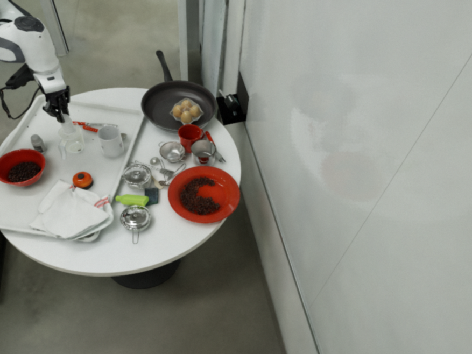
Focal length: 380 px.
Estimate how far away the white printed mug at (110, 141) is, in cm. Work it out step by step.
True size: about 12.8 cm
Opposite edges: (106, 124), (114, 158)
Apparent size = sqrt((114 - 106)^2 + (158 - 124)^2) = 35 px
Depth = focal length * true size / apparent size = 380 * 12.8 / 35 = 139.0 cm
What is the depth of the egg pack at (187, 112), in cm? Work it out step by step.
True size: about 9.9 cm
Opposite edges: (177, 103), (195, 120)
Apparent size = sqrt((195 - 177)^2 + (120 - 103)^2) = 25 px
Depth = focal length * true size / apparent size = 380 * 9.9 / 25 = 150.5 cm
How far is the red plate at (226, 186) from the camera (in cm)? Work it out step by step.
True size: about 25.9 cm
Opposite edges: (167, 194), (239, 194)
Apparent size = 239 - 167 = 72 px
Depth = focal length * true size / apparent size = 380 * 25.9 / 72 = 136.7 cm
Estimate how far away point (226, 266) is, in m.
2.05
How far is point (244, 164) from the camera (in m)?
2.07
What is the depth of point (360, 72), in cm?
82.0
